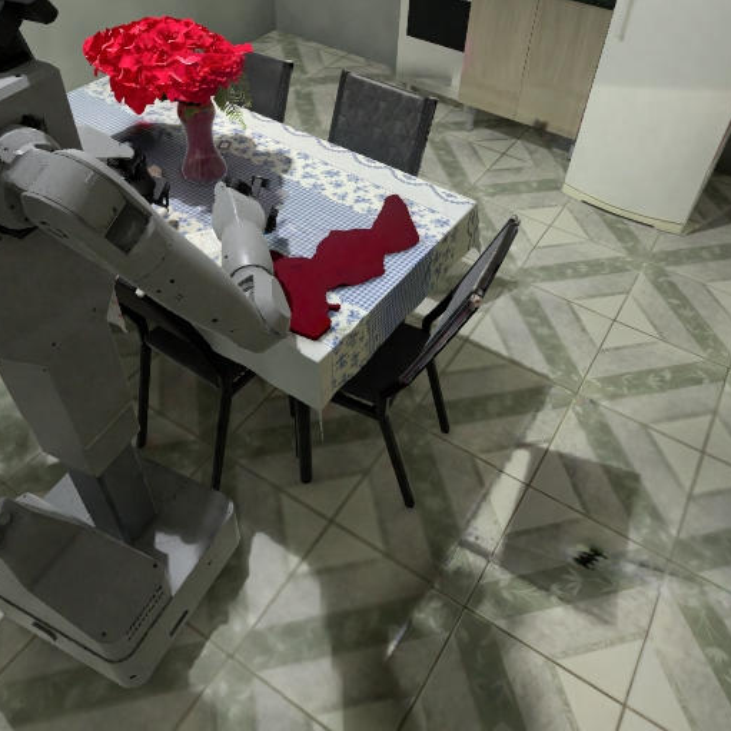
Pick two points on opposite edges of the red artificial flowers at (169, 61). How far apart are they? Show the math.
True size ~ 21.7 cm
Edges: (164, 101), (175, 18)
Size in pixels = sqrt((175 - 164)**2 + (101 - 18)**2) = 84 px
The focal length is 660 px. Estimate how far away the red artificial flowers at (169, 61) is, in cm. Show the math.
Distance = focal length * true size / size in pixels = 660 * 21.7 / 84 = 170.5 cm
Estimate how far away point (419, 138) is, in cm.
222.0
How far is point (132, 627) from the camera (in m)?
1.553
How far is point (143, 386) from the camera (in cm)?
214.5
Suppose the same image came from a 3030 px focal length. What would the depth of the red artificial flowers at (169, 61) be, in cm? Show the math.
Distance = focal length * true size / size in pixels = 3030 * 21.7 / 84 = 782.8 cm
